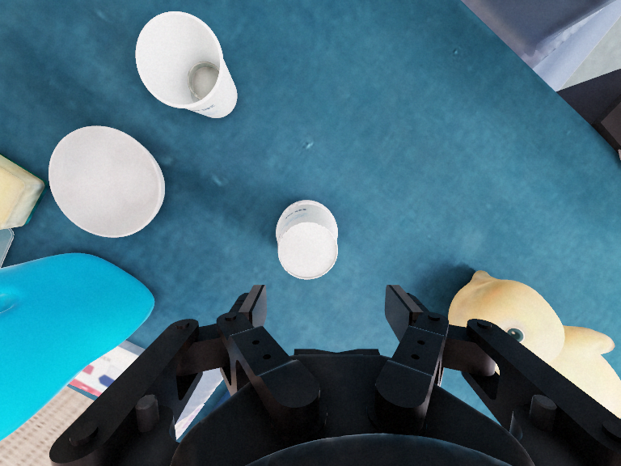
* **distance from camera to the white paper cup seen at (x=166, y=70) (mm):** 256
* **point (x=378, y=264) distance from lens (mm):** 351
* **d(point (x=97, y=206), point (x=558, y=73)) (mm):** 970
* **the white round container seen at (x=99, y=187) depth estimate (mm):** 308
